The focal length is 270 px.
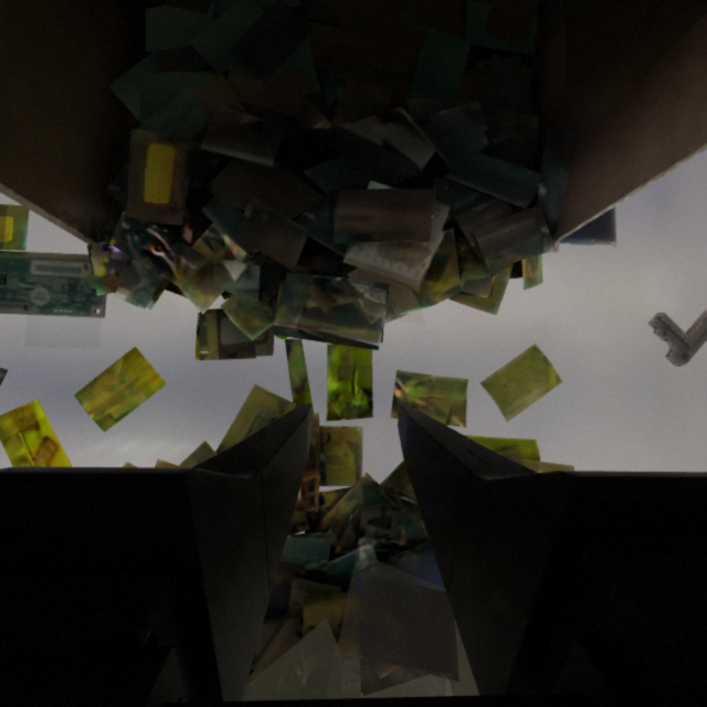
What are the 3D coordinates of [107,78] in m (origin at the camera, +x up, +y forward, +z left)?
(0.149, 0.146, 0.134)

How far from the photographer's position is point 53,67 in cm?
12.0

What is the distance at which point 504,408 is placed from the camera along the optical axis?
155mm

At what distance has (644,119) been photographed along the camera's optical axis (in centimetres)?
10.1

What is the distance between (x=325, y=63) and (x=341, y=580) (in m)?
0.27

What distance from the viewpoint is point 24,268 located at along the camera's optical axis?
149 millimetres

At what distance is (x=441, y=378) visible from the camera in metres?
0.15

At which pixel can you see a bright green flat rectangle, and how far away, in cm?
(356, 391), 15.2 cm

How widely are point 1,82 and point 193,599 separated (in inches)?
7.42

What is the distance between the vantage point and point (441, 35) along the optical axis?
5.78 inches

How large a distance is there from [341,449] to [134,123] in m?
0.21

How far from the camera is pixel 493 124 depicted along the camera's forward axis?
0.480 ft

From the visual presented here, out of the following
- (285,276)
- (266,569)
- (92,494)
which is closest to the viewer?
(92,494)

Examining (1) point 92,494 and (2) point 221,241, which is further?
(2) point 221,241

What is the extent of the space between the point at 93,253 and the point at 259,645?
212 mm

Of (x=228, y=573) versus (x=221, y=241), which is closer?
(x=228, y=573)

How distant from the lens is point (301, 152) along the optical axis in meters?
0.14

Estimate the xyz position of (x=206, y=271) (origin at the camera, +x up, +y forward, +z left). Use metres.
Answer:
(0.042, 0.136, 0.075)
